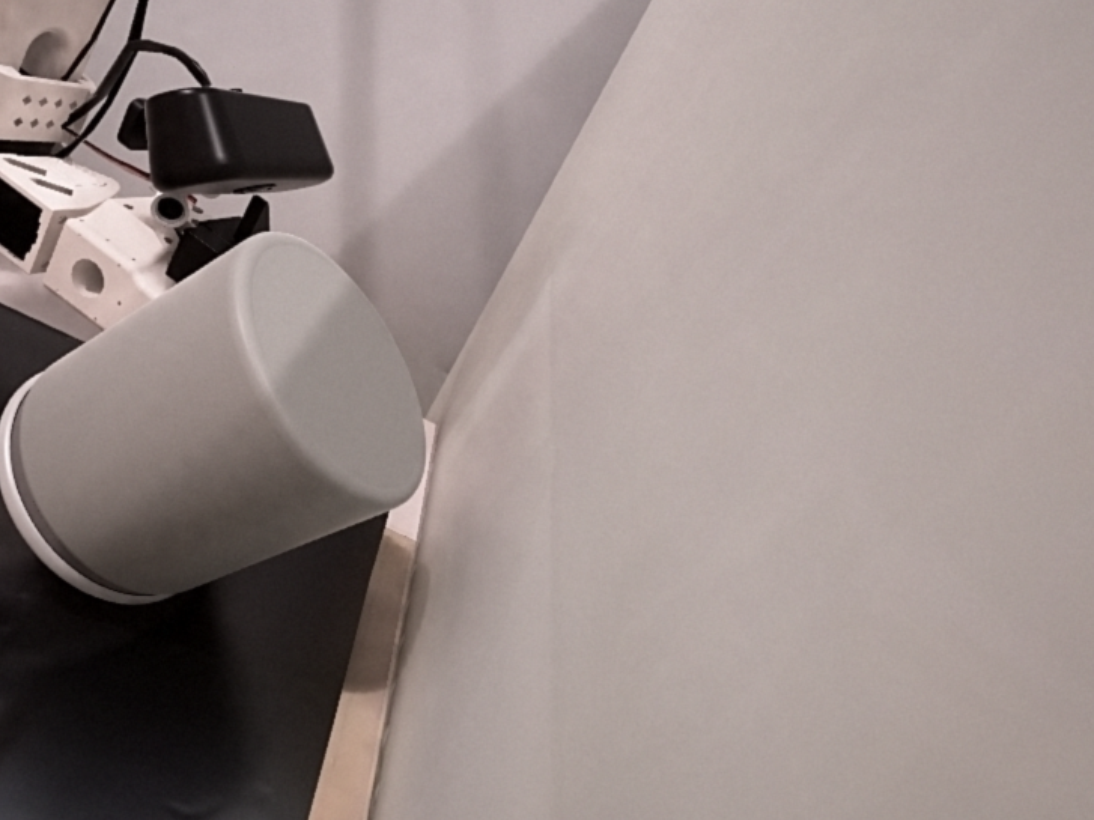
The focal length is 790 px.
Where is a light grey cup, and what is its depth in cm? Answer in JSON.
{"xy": [229, 410], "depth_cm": 20.4}
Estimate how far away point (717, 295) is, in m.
0.174
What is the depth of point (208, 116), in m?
0.260
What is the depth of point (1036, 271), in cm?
9.1
